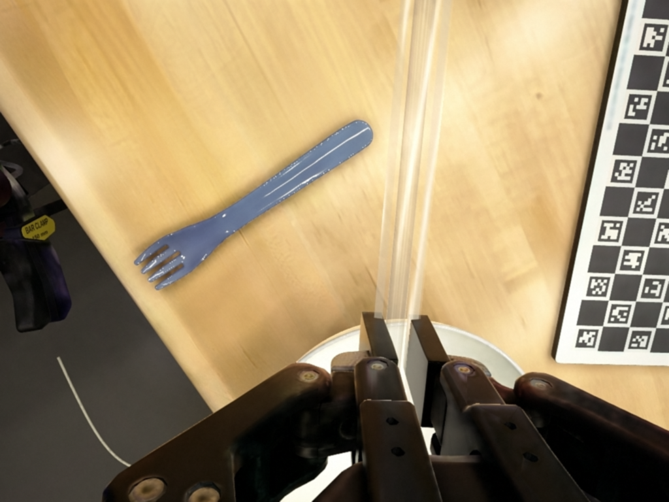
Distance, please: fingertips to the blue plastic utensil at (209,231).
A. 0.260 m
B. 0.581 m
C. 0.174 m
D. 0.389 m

C

